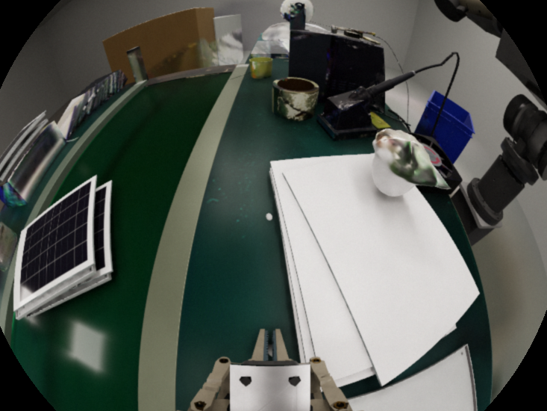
farther one between the yellowish cup @ (257, 67) and the white panel @ (375, 256): the yellowish cup
the black iron stand @ (339, 116) depth (from camera): 31.5 centimeters
depth reading for point (229, 223): 23.7 centimeters
range to point (83, 155): 36.9 centimeters
distance camera to point (110, 255): 20.1 centimeters
camera range to point (115, 90): 58.2 centimeters
point (282, 326)-to-point (295, 56) depth gap: 16.8 centimeters
